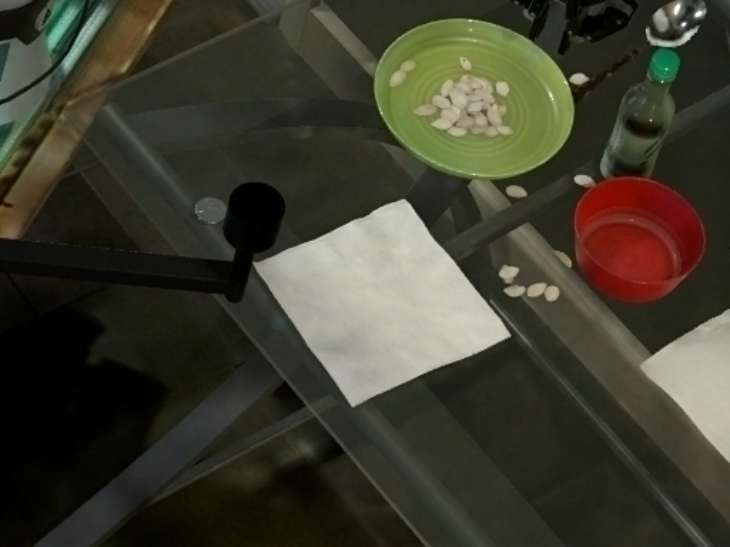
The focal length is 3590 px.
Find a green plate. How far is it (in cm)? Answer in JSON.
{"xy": [466, 155], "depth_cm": 327.3}
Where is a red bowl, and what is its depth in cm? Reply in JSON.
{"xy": [632, 228], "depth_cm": 326.7}
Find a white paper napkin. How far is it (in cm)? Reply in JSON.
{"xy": [369, 316], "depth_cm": 312.7}
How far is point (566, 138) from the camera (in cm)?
329.3
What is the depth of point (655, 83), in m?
3.20
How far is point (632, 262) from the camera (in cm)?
324.1
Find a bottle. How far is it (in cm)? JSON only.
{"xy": [628, 144], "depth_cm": 325.1}
